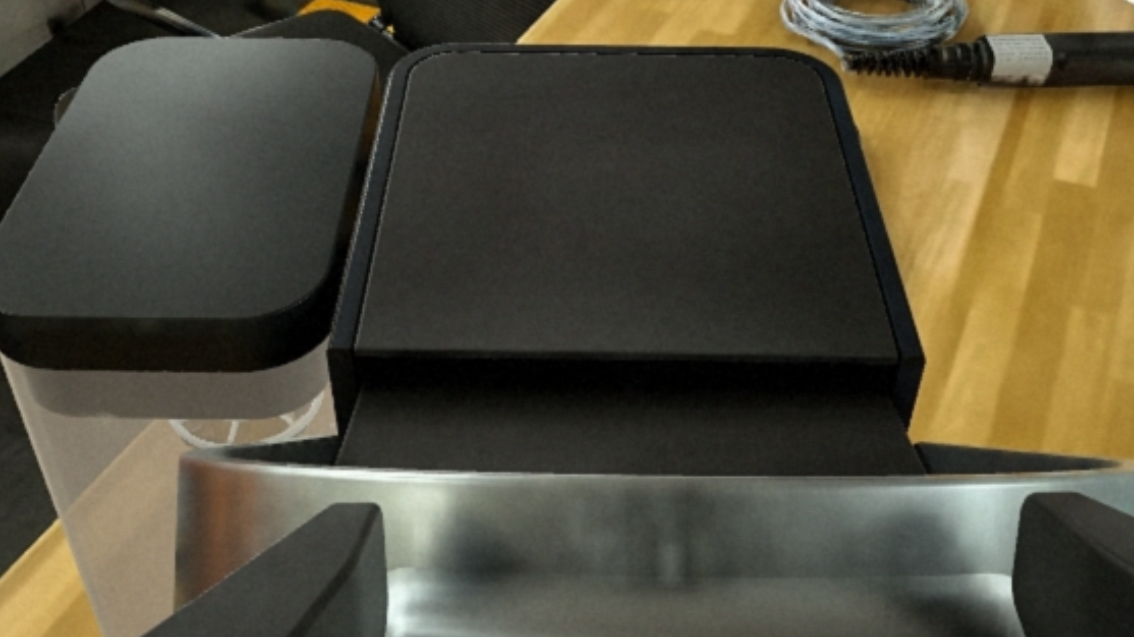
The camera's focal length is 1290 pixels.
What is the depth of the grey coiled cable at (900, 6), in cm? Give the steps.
Physical size: about 13.6 cm
Opposite edges: (790, 6), (966, 6)
Size in the image = 966 - 790 = 176 px
Distance = focal length * physical size / size in the image = 1290 * 13.6 / 176 = 99.7 cm
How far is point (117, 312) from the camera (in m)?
0.266
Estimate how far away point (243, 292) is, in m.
0.271
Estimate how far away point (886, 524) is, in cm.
11.1
